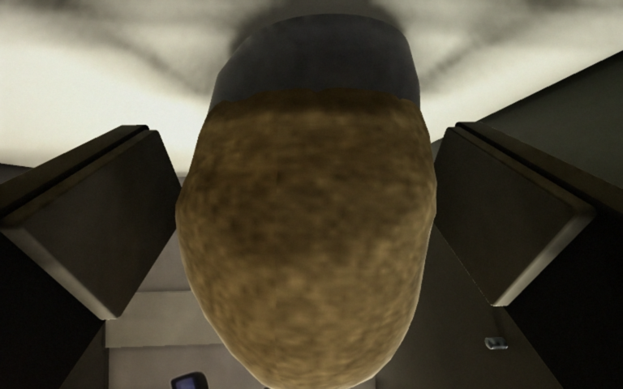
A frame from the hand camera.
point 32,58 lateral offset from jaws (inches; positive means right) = -3.0
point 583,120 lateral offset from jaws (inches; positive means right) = +3.6
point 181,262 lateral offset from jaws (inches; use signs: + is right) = -6.9
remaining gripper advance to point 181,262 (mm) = 146
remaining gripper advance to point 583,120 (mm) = 12
